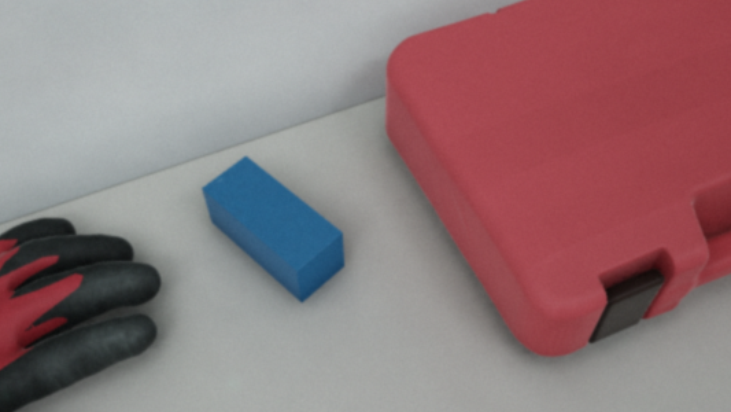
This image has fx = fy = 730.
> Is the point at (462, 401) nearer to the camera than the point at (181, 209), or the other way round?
the point at (462, 401)
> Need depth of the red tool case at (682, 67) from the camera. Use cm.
approx. 43.8 cm
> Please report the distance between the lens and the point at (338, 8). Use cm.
approx. 45.4 cm
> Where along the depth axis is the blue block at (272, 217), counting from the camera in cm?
approx. 41.6 cm
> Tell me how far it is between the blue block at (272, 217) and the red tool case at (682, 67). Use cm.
approx. 24.9 cm
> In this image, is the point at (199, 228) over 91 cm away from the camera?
no
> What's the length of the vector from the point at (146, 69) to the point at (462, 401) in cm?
approx. 25.8 cm
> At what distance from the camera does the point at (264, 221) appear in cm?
approx. 41.4 cm
